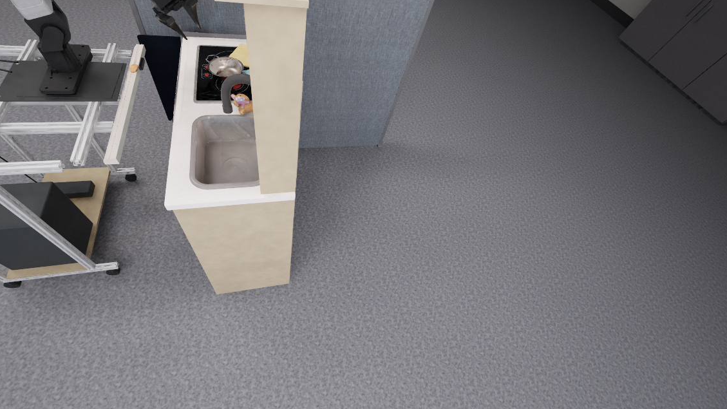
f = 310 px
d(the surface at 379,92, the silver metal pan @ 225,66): 75.5 centimeters.
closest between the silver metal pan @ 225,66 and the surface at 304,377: The silver metal pan @ 225,66.
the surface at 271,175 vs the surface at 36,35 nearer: The surface at 271,175.
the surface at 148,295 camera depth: 111.9 centimeters.
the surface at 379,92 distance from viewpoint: 148.3 centimeters.
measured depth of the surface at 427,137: 194.2 centimeters.
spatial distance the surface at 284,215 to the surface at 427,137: 135.0 centimeters.
